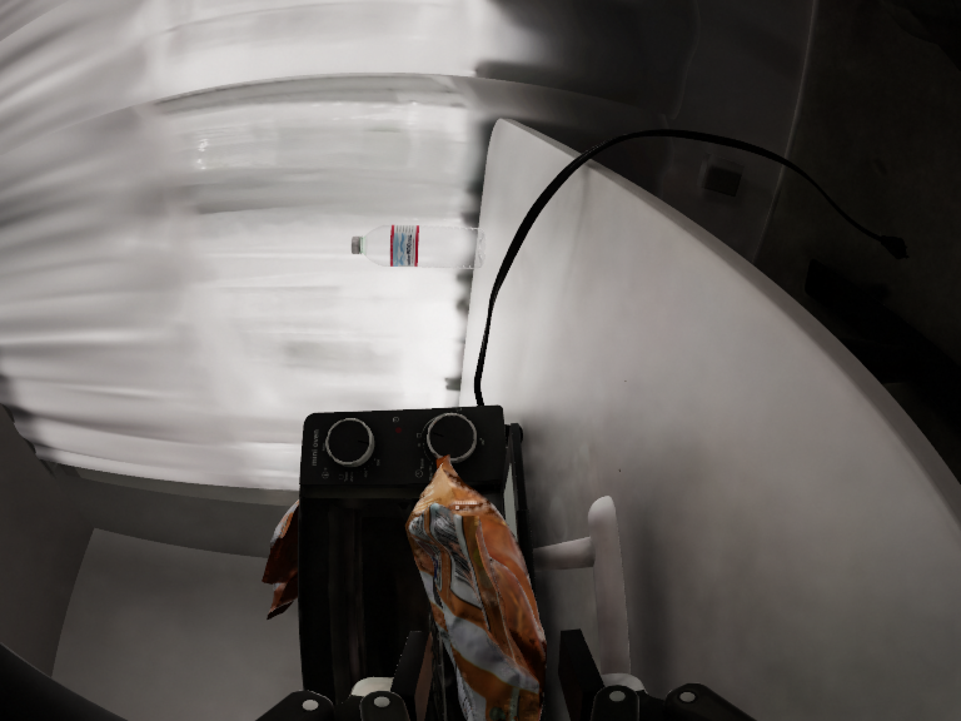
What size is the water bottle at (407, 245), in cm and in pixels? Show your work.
True size ~ 18.1 cm
Edge pixels: (359, 244), (485, 248)
Apparent size = sqrt((485 - 359)**2 + (248 - 244)**2) = 126 px
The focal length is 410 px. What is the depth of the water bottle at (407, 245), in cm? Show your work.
Distance from the camera = focal length * true size / apparent size = 410 * 18.1 / 126 = 58.9 cm
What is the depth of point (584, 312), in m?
0.245
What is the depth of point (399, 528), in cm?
50.2
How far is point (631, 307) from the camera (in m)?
0.189
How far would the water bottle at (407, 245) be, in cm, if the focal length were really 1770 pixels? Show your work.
Distance from the camera = focal length * true size / apparent size = 1770 * 18.1 / 126 = 254.3 cm
